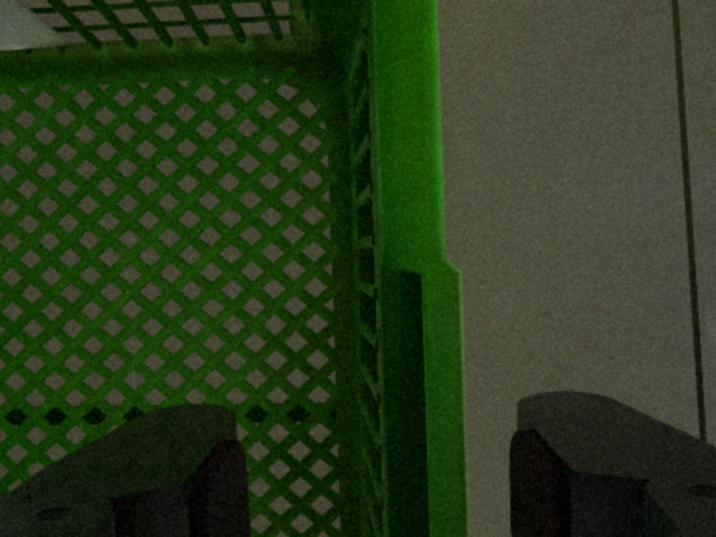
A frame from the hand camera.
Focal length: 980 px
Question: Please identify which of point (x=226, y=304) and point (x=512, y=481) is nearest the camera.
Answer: point (x=512, y=481)

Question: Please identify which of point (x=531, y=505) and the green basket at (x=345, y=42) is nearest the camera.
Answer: point (x=531, y=505)

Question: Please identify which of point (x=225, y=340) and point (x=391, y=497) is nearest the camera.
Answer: point (x=391, y=497)

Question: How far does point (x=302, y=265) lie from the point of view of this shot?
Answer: 11.4 inches

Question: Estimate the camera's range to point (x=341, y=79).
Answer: 11.0 inches

